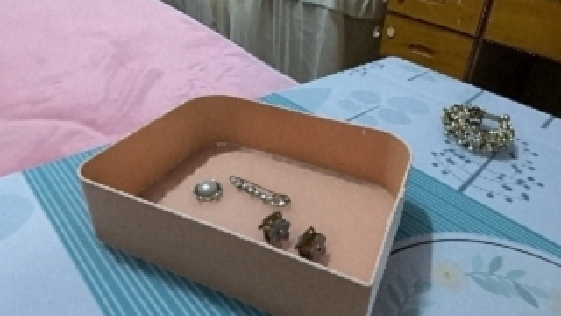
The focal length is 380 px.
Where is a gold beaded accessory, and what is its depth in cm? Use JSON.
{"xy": [453, 114], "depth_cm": 36.9}
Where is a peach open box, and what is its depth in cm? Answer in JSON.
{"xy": [351, 197], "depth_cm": 28.2}
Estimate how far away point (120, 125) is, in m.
0.58
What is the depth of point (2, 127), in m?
0.56
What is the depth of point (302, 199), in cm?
27.7
